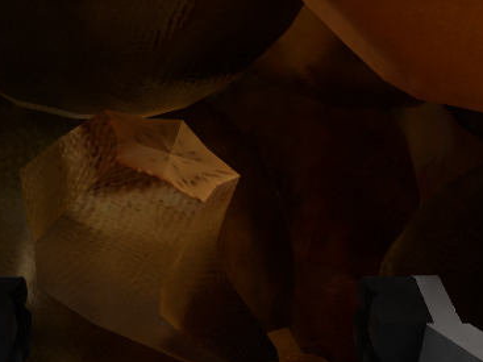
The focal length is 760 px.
the spot at (34, 279) L/R of the gripper - Left
